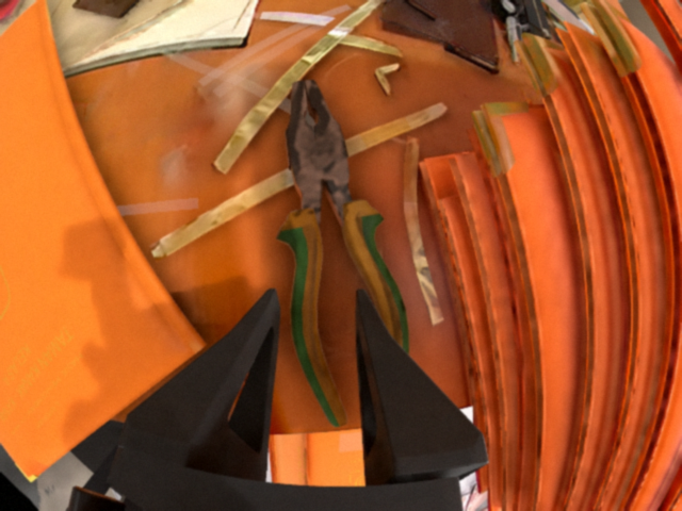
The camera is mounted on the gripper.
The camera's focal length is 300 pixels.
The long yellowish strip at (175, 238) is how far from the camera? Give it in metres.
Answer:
0.131
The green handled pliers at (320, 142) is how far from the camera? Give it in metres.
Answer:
0.132
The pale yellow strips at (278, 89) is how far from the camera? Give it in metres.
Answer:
0.138
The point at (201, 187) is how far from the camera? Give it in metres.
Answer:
0.135
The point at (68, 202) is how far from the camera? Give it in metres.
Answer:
0.104
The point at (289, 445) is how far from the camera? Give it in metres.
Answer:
0.423
